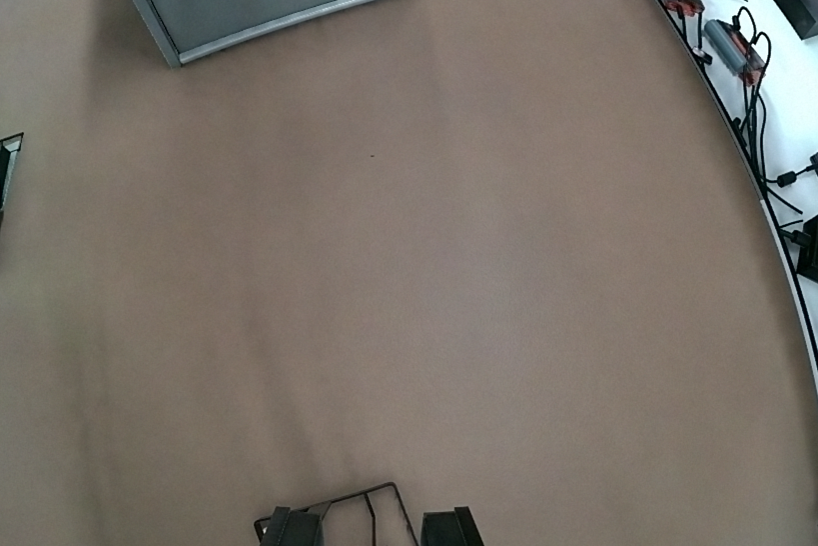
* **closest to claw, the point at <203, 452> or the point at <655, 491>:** The point at <203, 452>
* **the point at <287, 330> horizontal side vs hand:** Left
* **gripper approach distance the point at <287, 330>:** 30.2 cm
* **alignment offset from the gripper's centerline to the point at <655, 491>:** Right: 26.5 cm, down: 13.1 cm
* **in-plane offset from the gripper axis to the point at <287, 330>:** Left: 8.0 cm, up: 3.3 cm
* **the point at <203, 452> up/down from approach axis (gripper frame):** Down: 8.5 cm
